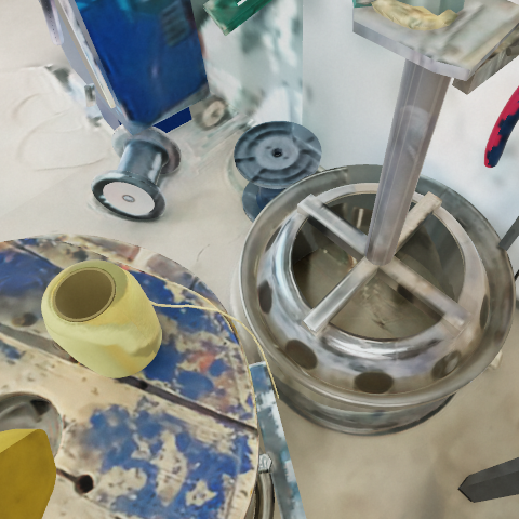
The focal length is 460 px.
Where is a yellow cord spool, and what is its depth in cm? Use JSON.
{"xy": [100, 307], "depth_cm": 40.8}
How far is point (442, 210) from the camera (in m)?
1.111
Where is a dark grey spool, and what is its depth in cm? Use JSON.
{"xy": [159, 150], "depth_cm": 147.6}
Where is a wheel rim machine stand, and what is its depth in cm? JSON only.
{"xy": [355, 389], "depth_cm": 97.0}
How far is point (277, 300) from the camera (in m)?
1.014
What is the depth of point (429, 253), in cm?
134.5
